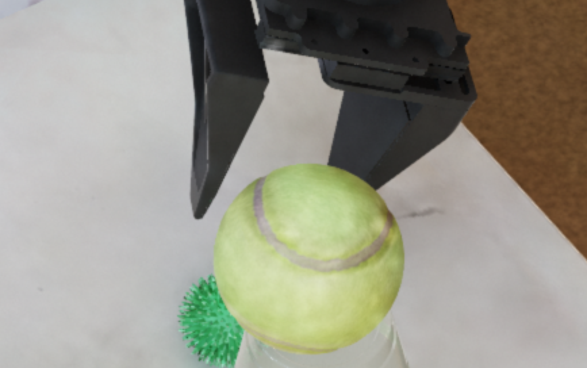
How far back from the lens is the spot at x=391, y=29?
A: 170.5 cm
B: 115.8 cm
C: 78.7 cm
C
From the camera's point of view, how much farther is the spot at x=559, y=48 than the spot at x=27, y=324?
A: 22.6 cm
B: 40.1 cm
C: 127.2 cm
D: 71.5 cm
C
Tell me: the tennis ball located at x=302, y=226 or the spot at x=165, y=199, which is nearer the camera?
A: the tennis ball located at x=302, y=226
B: the spot at x=165, y=199
A
Compared with the spot at x=130, y=23, is the spot at x=206, y=333 farther from the camera?
A: Yes
B: No
B
